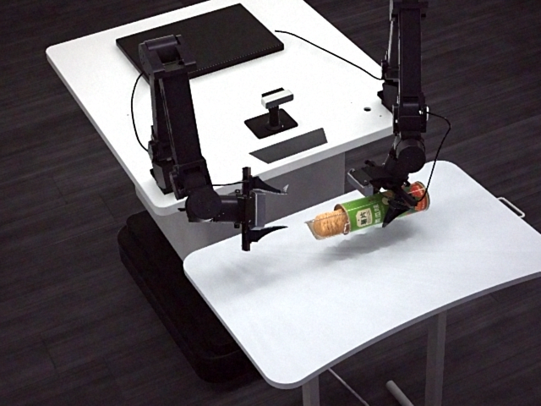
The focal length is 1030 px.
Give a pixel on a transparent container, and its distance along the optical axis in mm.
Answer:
[328, 227], 2160 mm

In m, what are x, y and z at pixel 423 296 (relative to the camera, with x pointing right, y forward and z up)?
(0.314, 2.113, -0.191)

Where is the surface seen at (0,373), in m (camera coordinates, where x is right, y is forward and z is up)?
(-0.766, 2.925, -0.483)

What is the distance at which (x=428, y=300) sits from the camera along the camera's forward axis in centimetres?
210.2

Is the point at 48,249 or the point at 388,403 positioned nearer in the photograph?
the point at 388,403

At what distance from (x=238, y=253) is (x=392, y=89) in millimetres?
559

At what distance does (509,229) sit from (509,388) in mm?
673

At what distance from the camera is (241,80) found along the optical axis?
8.672 ft

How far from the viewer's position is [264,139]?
96.41 inches

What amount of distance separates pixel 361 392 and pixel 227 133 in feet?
2.71

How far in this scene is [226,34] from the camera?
2779 millimetres

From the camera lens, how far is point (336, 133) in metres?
2.46

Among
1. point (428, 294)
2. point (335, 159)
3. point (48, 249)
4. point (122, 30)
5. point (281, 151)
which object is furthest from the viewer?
point (48, 249)

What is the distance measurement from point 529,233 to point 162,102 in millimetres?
844

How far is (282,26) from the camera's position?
2842 mm

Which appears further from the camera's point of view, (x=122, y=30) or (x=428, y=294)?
(x=122, y=30)

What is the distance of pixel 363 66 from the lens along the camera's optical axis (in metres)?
2.68

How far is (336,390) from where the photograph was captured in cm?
279.8
